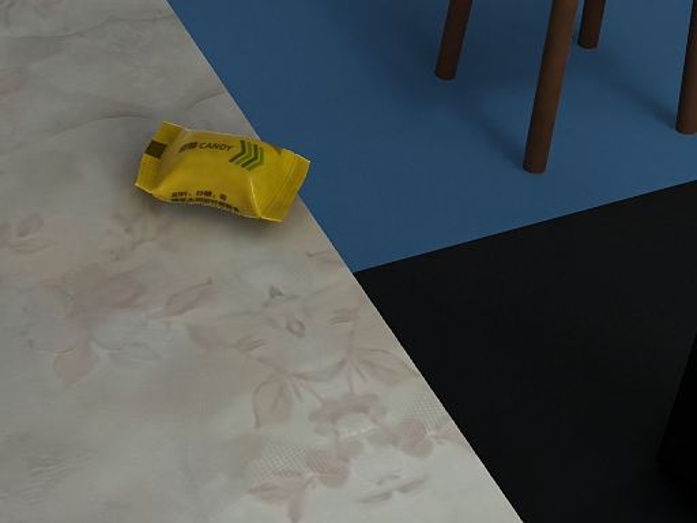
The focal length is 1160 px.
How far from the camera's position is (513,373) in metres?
0.766

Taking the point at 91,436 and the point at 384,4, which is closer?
the point at 91,436

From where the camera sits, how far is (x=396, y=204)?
4.243ft

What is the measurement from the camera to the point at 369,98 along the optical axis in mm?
1456

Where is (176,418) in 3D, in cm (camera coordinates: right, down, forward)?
(-4.1, 3.8, 27.8)

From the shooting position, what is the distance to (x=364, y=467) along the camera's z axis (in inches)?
10.58

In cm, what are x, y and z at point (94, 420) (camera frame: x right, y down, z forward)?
(-6.1, 3.8, 27.7)

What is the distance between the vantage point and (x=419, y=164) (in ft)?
4.441

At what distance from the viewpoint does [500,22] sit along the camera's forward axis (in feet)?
5.299

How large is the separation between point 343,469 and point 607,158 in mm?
1162

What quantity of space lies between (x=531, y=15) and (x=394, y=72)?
25.8cm

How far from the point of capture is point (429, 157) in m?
1.365

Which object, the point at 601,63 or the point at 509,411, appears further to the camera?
the point at 601,63

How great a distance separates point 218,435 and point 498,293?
1.864 ft

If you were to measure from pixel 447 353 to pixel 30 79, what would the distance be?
17.45 inches

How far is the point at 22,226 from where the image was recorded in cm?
33.0

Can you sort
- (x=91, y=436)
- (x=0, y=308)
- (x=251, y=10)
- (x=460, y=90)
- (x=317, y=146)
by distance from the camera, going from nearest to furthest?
(x=91, y=436)
(x=0, y=308)
(x=317, y=146)
(x=460, y=90)
(x=251, y=10)

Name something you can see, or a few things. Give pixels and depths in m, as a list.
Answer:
- yellow wrapped candy (170, 176): 0.331 m
